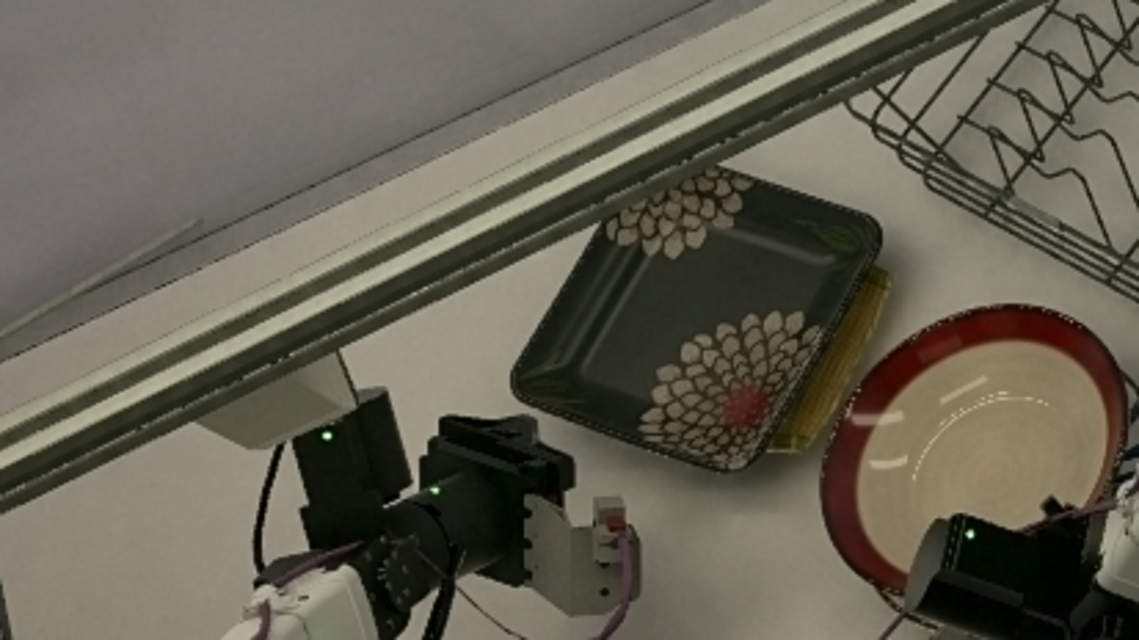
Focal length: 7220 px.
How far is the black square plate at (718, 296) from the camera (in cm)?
474.0
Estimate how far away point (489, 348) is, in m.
4.618
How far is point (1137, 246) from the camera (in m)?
4.436
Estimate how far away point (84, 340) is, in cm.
475.9
